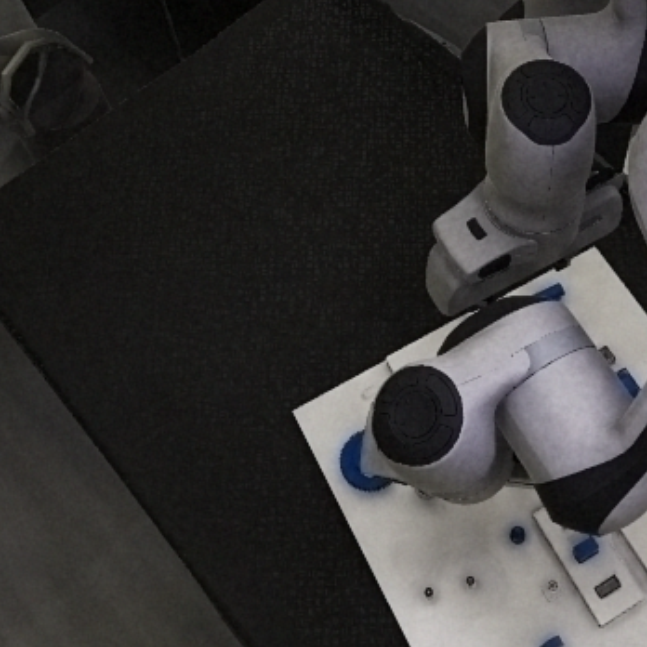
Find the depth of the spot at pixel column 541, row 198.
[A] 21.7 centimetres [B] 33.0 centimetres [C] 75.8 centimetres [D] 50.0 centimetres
[C]

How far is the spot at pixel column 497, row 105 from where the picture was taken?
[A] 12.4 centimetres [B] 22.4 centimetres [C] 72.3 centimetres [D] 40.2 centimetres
[C]

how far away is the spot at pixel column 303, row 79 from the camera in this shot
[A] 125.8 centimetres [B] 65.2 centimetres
[A]

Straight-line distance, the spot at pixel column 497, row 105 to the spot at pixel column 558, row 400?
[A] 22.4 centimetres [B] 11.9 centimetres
[A]

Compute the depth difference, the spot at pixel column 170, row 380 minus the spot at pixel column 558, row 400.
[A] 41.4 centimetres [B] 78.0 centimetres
[A]

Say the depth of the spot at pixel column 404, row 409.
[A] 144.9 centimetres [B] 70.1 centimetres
[B]

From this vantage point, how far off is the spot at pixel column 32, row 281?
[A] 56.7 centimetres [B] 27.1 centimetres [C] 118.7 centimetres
[C]

